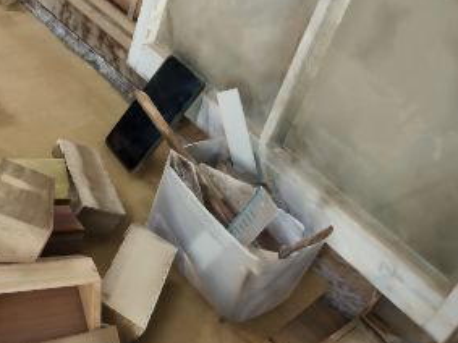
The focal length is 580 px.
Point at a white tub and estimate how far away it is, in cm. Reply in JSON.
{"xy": [264, 287], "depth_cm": 59.7}
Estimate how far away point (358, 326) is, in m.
0.656
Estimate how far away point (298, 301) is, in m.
0.692
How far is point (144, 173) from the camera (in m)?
0.817
